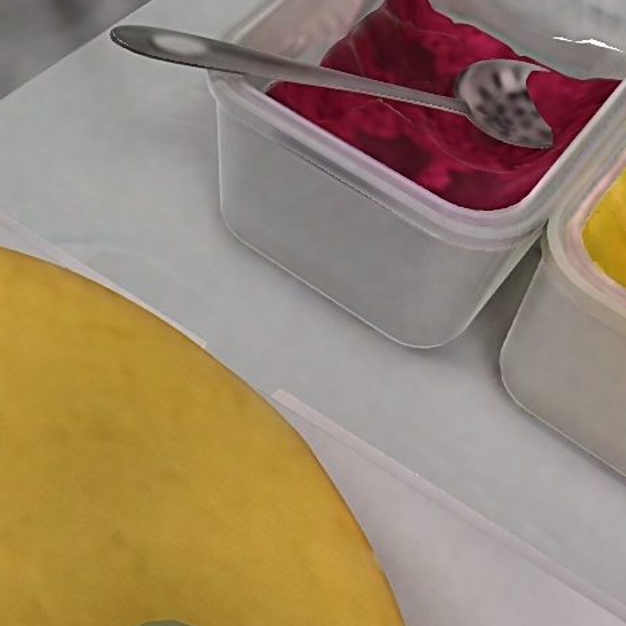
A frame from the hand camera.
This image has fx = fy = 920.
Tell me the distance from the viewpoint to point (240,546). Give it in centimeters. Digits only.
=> 16.7
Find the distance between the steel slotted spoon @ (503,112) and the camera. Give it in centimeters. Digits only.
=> 49.3
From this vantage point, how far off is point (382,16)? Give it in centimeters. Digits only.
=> 49.4
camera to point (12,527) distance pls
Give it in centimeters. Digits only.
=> 16.1
